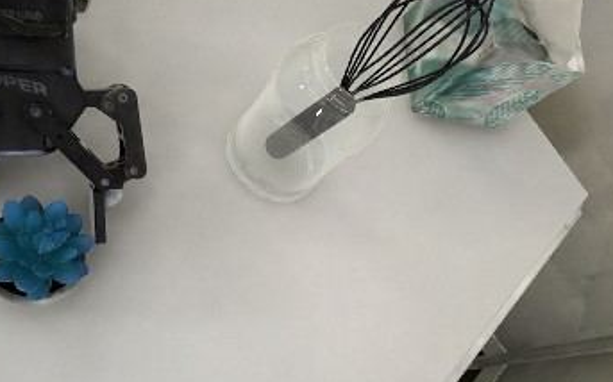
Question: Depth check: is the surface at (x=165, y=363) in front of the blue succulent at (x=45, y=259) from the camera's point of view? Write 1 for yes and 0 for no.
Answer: 0

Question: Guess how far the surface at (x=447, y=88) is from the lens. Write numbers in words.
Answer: fifty-six centimetres

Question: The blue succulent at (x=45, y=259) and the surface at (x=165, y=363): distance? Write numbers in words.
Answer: twelve centimetres

